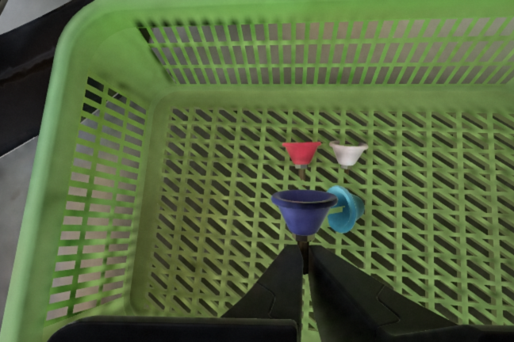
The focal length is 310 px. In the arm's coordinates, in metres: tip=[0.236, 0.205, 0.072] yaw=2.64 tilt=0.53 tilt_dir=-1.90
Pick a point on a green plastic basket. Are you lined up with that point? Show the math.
Green plastic basket: at (132, 72)
Spot straight below the gripper: (300, 261)
Error right in the picture ≈ -0.094 m
Error up in the picture ≈ 0.106 m
Picture right, in the arm's axes = (cos(yaw), sin(yaw)) = (cos(2.64), sin(2.64)) = (-0.877, 0.481)
Picture up, in the arm's axes = (-sin(yaw), cos(yaw)) = (-0.481, -0.877)
Move = error right × picture right + error up × picture up = -0.094 × (-0.877, 0.481) + 0.106 × (-0.481, -0.877) = (0.031, -0.138) m
Goal = tip + move = (0.236, 0.205) + (0.031, -0.138) = (0.267, 0.067) m
Distance to move = √(0.031² + (-0.138)²) = 0.141 m
Lined up (within 0.02 m)? 0.141 ≥ 0.02, so no
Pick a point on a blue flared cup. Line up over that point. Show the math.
Blue flared cup: at (352, 211)
Spot straight below the gripper: (300, 261)
Error right in the picture ≈ 0.027 m
Error up in the picture ≈ 0.025 m
Picture right, in the arm's axes = (cos(yaw), sin(yaw)) = (cos(2.64), sin(2.64)) = (-0.877, 0.481)
Picture up, in the arm's axes = (-sin(yaw), cos(yaw)) = (-0.481, -0.877)
Move = error right × picture right + error up × picture up = 0.027 × (-0.877, 0.481) + 0.025 × (-0.481, -0.877) = (-0.036, -0.009) m
Goal = tip + move = (0.236, 0.205) + (-0.036, -0.009) = (0.200, 0.196) m
Distance to move = √((-0.036)² + (-0.009)²) = 0.037 m
Lined up already (within 0.02 m)? 0.037 ≥ 0.02, so no
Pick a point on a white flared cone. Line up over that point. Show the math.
White flared cone: at (347, 160)
Spot straight below the gripper: (300, 261)
Error right in the picture ≈ 0.029 m
Error up in the picture ≈ 0.057 m
Picture right, in the arm's axes = (cos(yaw), sin(yaw)) = (cos(2.64), sin(2.64)) = (-0.877, 0.481)
Picture up, in the arm's axes = (-sin(yaw), cos(yaw)) = (-0.481, -0.877)
Move = error right × picture right + error up × picture up = 0.029 × (-0.877, 0.481) + 0.057 × (-0.481, -0.877) = (-0.053, -0.036) m
Goal = tip + move = (0.236, 0.205) + (-0.053, -0.036) = (0.183, 0.169) m
Distance to move = √((-0.053)² + (-0.036)²) = 0.064 m
Lined up already (within 0.02 m)? 0.064 ≥ 0.02, so no
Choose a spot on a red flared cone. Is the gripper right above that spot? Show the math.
Red flared cone: at (301, 154)
Spot straight below the gripper: (300, 261)
Error right in the picture ≈ 0.003 m
Error up in the picture ≈ 0.060 m
Picture right, in the arm's axes = (cos(yaw), sin(yaw)) = (cos(2.64), sin(2.64)) = (-0.877, 0.481)
Picture up, in the arm's axes = (-sin(yaw), cos(yaw)) = (-0.481, -0.877)
Move = error right × picture right + error up × picture up = 0.003 × (-0.877, 0.481) + 0.060 × (-0.481, -0.877) = (-0.031, -0.051) m
Goal = tip + move = (0.236, 0.205) + (-0.031, -0.051) = (0.205, 0.154) m
Distance to move = √((-0.031)² + (-0.051)²) = 0.060 m
Lined up (within 0.02 m)? 0.060 ≥ 0.02, so no
